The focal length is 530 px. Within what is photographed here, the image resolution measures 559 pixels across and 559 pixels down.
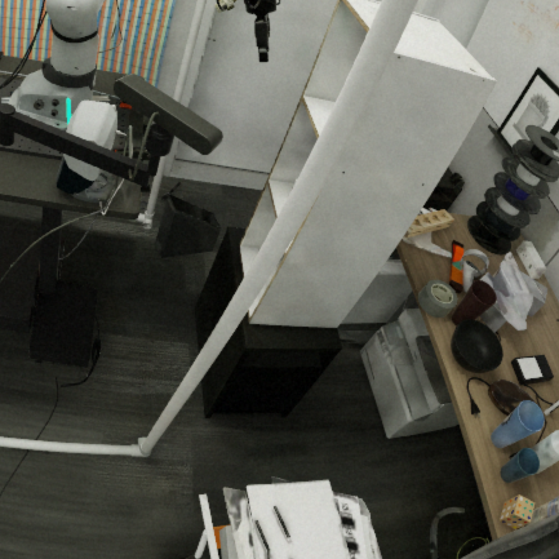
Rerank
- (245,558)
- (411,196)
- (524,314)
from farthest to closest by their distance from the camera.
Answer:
(524,314), (411,196), (245,558)

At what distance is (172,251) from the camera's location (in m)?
2.251

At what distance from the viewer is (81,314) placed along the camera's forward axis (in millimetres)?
1775

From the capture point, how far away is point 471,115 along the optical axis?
110.2 cm

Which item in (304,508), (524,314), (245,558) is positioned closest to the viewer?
(245,558)

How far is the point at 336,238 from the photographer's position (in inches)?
52.65

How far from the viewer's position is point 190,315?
2128 millimetres

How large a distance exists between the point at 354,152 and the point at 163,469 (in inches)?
47.62

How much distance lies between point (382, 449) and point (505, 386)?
74.8 centimetres

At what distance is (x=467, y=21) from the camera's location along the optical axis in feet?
7.116

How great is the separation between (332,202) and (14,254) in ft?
3.891

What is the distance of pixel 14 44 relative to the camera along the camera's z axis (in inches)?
70.55

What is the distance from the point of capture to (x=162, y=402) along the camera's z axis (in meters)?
1.851

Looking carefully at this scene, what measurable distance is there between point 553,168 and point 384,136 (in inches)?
36.00

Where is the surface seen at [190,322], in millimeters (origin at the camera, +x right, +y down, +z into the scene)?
(-350, 175, 2109)

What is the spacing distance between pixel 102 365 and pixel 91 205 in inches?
35.53

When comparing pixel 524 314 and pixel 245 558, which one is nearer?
pixel 245 558

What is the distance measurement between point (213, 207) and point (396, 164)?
4.987 feet

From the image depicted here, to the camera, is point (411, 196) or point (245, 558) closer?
point (245, 558)

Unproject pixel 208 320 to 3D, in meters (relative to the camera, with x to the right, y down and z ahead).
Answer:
(-0.255, 0.154, 1.939)

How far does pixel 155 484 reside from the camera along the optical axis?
1656 millimetres

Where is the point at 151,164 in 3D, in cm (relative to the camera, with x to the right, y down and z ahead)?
(-18.8, -16.8, 74.8)
